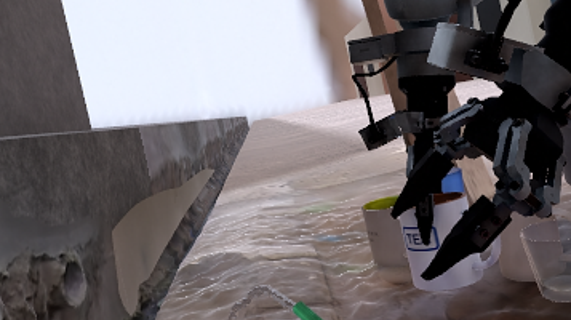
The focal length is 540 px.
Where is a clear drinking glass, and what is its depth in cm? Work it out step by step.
Pixel: (546, 248)
Edge pixels: (554, 220), (557, 302)
Size in the image = √((557 - 554)² + (302 - 220)²) = 82 px
Real size ≈ 9.9 cm
Depth = focal length × real size / size in the image = 540 × 9.9 / 82 = 65.2 cm
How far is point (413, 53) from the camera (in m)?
0.636
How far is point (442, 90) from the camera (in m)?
0.632
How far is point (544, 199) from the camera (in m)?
0.300
